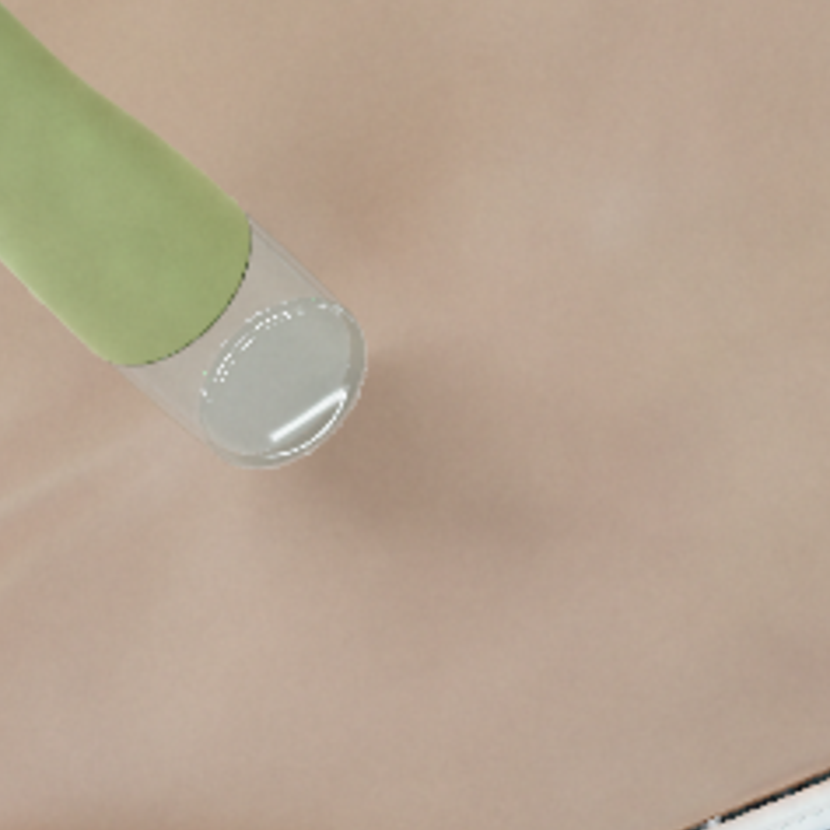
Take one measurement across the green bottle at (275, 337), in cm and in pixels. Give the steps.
Actual size ≈ 7.3 cm
Opposite edges: (187, 433), (325, 284)
Size in pixels = √((325 − 187)² + (433 − 284)²) = 203 px
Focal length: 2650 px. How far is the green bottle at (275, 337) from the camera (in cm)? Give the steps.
Depth = focal length × actual size / size in pixels = 2650 × 7.3 / 203 = 95.3 cm
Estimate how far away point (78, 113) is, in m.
0.853
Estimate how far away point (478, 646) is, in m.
0.882
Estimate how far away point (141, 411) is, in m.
1.024
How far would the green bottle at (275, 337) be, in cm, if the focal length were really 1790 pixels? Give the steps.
Depth = focal length × actual size / size in pixels = 1790 × 7.3 / 203 = 64.4 cm
